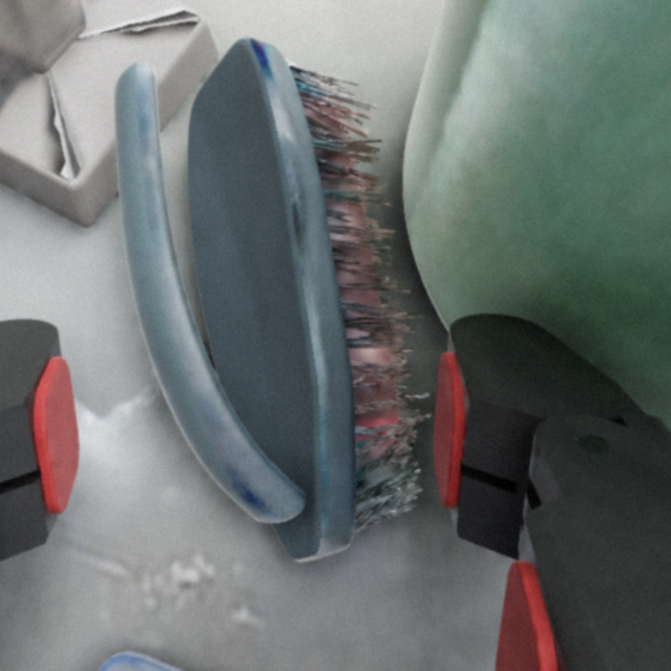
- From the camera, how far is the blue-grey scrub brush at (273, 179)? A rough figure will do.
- ~21 cm.
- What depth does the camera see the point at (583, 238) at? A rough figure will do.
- ~16 cm.
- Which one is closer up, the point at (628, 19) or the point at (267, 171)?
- The point at (628, 19).
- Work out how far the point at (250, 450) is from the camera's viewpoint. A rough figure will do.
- ~19 cm.
